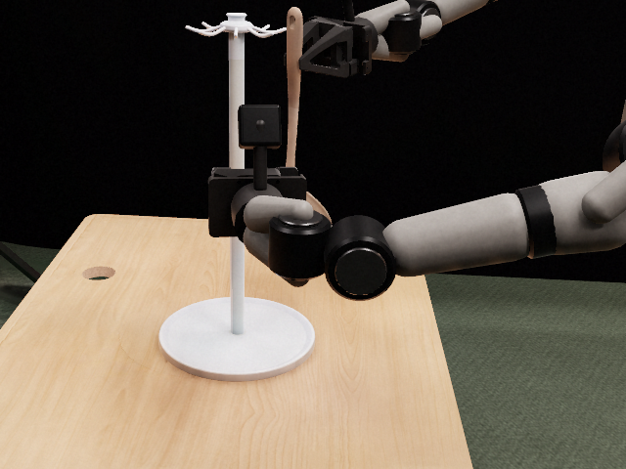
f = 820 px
[request] What is the direct line distance between the beige slotted skimmer seen at column 291, row 25 and the white utensil stand seen at column 207, row 348? Roughly is fine.
[reply] 0.4 metres
[request] Distance of the white utensil stand seen at column 207, row 348 from the lens? Roughly is fine.
[reply] 1.1 metres
[request] Now find how far pixel column 431, row 106 is from pixel column 24, row 452. Roughly is fine.
[reply] 1.6 metres
